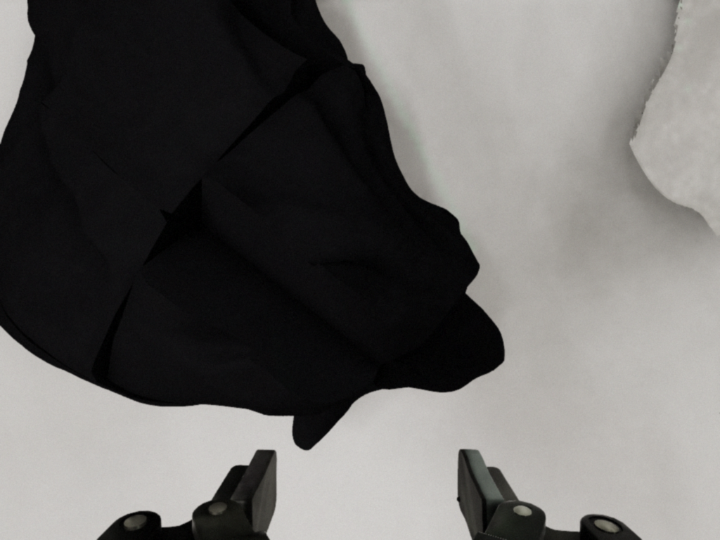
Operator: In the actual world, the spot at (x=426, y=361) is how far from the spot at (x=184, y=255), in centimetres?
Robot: around 9.9 centimetres
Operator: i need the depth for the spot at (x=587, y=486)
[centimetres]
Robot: around 33.5 centimetres
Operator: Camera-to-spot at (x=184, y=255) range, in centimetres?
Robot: around 19.3 centimetres
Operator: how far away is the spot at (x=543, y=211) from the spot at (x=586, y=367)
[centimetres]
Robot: around 10.3 centimetres
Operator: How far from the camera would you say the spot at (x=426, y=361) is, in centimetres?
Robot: around 19.0 centimetres
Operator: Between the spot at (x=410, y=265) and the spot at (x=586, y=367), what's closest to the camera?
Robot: the spot at (x=410, y=265)
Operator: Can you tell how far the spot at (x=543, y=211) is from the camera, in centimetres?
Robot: around 31.2 centimetres
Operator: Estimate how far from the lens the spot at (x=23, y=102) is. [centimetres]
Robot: around 23.5 centimetres
